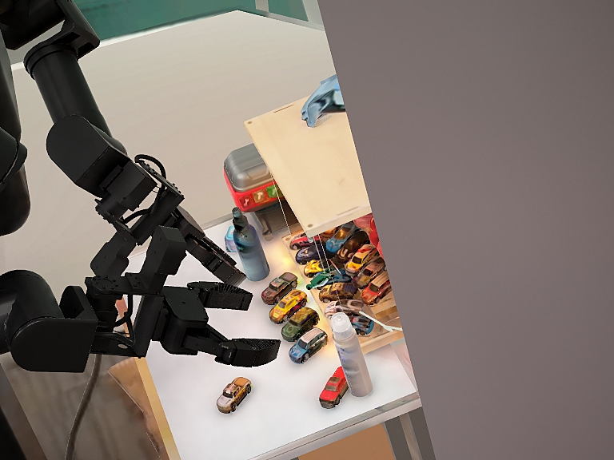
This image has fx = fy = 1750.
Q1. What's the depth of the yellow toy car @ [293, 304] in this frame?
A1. 8.9 feet from the camera.

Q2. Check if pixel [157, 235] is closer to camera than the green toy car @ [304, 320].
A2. Yes.

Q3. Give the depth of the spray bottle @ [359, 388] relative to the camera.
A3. I'd say 8.3 feet.

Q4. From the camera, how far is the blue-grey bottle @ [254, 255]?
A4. I'd say 9.1 feet.

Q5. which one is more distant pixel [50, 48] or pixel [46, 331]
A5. Looks like pixel [50, 48].

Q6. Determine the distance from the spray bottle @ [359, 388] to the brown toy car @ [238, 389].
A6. roughly 0.6 feet

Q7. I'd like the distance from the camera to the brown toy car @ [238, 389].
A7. Estimated at 8.5 feet.

